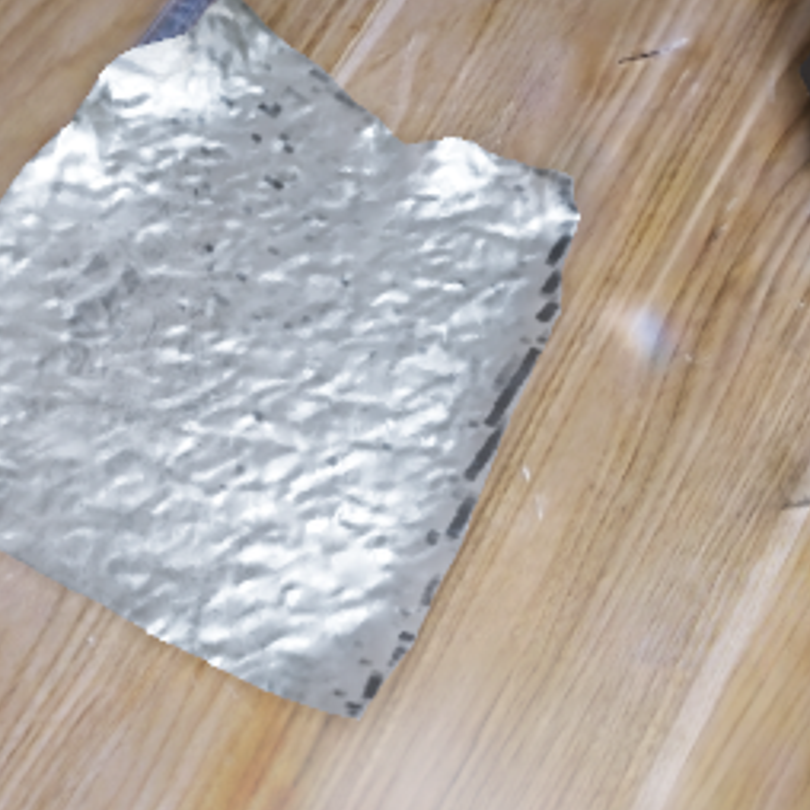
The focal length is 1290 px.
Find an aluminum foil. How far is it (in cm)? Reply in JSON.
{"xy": [307, 294], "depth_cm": 57.0}
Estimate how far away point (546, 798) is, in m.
0.521
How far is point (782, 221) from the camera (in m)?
0.609
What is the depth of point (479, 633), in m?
0.537
